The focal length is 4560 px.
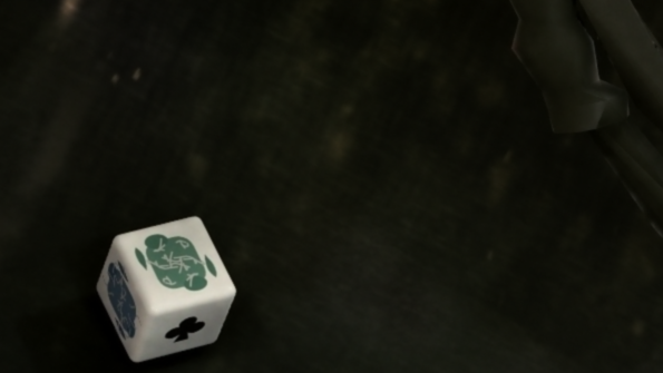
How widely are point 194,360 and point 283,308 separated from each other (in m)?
0.02

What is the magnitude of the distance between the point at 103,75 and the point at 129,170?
0.02m

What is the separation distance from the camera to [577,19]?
0.48m

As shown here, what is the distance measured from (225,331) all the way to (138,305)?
0.02 meters

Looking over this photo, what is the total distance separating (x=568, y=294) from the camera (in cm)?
77.3

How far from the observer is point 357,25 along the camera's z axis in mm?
794

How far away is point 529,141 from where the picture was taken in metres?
0.79

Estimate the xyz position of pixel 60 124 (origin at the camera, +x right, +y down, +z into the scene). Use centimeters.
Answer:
(-4.6, -1.0, 76.6)

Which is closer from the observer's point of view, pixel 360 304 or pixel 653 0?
pixel 360 304

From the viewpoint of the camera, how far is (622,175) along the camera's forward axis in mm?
492

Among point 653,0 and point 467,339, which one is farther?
point 653,0

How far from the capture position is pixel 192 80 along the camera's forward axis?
0.78 m

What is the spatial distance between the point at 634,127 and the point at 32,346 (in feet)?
0.87

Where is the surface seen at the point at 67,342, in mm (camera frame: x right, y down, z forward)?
(-43, 25, 742)

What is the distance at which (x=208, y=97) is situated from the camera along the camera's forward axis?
77.7 centimetres

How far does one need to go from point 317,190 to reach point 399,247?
0.056 ft

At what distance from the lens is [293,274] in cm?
76.1

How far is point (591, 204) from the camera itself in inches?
30.90

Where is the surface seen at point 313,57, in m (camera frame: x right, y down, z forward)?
(-0.003, -0.022, 0.788)

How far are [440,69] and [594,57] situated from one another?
0.31 m
